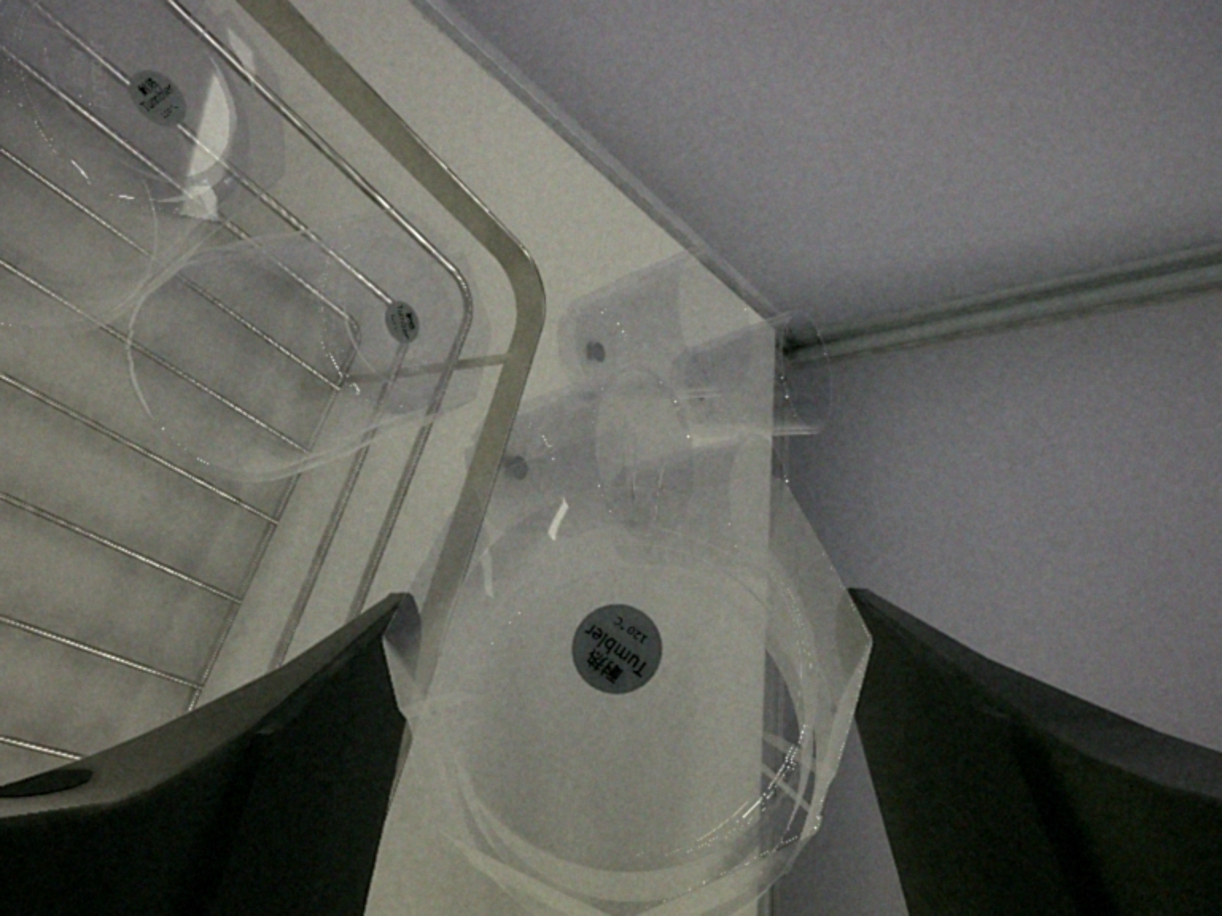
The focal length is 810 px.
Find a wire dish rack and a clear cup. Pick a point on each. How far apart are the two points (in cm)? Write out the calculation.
Wire dish rack: pixel (314, 48), depth ≈ 23.0 cm
Clear cup: pixel (578, 759), depth ≈ 10.8 cm
Gap in the image plane ≈ 17.6 cm
Depth gap = 23.0 − 10.8 = 12.2 cm
Distance = √(gap in the image plane² + depth gap²) = √(17.6² + 12.2²) = 21.4 cm
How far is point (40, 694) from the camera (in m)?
0.252
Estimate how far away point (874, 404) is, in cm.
76.1
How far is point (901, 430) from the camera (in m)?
0.738
